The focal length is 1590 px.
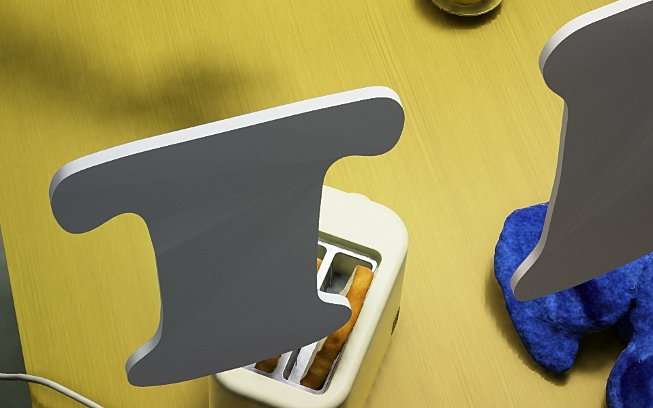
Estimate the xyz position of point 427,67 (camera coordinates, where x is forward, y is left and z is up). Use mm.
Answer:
(1719, -109, 149)

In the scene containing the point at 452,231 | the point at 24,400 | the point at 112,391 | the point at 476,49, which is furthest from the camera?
the point at 24,400

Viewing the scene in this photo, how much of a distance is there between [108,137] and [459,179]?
0.370m

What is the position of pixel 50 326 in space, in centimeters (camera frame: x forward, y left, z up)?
(154.3, 26.8, -11.9)

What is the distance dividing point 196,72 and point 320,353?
0.478m

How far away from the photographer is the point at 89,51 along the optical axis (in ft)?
5.627

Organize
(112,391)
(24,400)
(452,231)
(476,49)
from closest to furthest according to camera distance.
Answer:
1. (112,391)
2. (452,231)
3. (476,49)
4. (24,400)

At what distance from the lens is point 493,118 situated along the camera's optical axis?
1.686 meters

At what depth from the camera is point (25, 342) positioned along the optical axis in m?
1.534

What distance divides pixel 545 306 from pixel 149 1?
1.865 feet

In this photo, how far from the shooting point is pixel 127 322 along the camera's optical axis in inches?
60.95

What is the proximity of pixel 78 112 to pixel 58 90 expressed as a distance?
3.6 cm

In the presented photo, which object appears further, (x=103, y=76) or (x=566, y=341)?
(x=103, y=76)

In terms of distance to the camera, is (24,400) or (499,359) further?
(24,400)

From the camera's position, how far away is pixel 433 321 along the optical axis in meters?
1.559

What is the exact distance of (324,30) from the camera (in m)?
1.740

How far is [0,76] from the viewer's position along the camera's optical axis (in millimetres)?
1694

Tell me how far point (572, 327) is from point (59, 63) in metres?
0.618

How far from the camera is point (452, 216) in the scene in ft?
5.320

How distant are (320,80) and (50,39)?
11.70 inches

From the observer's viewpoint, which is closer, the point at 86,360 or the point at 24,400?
the point at 86,360

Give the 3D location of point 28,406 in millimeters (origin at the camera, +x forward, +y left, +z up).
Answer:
(2297, 430, -293)

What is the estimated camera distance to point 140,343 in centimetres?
153.7
